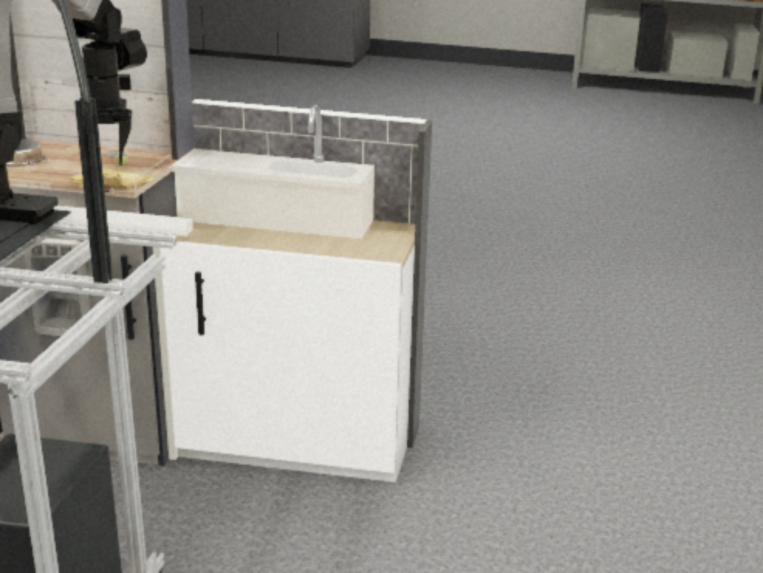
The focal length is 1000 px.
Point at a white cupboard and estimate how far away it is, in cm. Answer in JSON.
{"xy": [325, 366], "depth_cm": 193.7}
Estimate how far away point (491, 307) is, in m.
2.848
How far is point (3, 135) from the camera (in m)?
1.554
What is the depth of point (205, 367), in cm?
196.9
